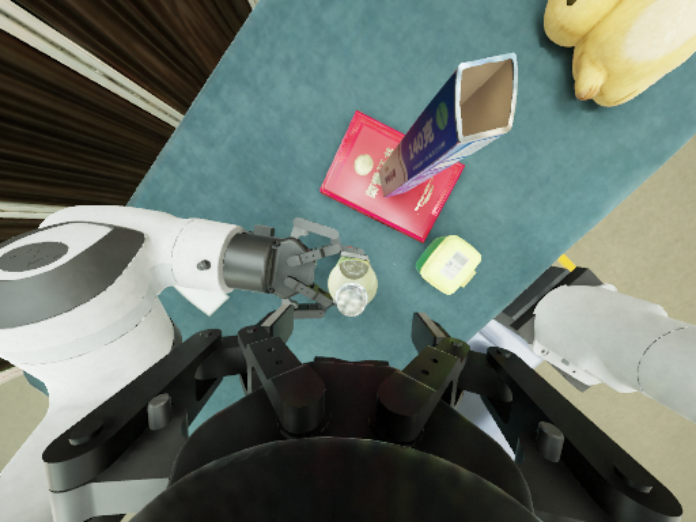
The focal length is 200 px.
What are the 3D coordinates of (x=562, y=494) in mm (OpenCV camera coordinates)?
(50, 54, 47)

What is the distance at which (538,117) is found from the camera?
0.35 metres

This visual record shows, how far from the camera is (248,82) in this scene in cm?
35.9

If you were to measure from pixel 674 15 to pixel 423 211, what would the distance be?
0.34 metres

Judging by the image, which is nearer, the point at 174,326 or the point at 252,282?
the point at 252,282

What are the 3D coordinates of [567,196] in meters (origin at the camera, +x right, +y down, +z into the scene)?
(0.407, -0.120, 0.374)

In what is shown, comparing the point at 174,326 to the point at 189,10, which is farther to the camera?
the point at 189,10

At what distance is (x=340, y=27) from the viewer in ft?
1.12

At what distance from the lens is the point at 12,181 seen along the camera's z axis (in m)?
0.62

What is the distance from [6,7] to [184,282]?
69.8 centimetres

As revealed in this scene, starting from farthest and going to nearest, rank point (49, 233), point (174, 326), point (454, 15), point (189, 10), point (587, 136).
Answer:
1. point (189, 10)
2. point (587, 136)
3. point (454, 15)
4. point (174, 326)
5. point (49, 233)

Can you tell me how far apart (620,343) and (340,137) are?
0.53 m

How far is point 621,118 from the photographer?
351 millimetres

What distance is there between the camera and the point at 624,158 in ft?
1.19

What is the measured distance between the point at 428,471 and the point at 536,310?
0.52m

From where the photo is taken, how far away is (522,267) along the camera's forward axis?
0.40 metres

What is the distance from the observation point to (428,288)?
1.345ft
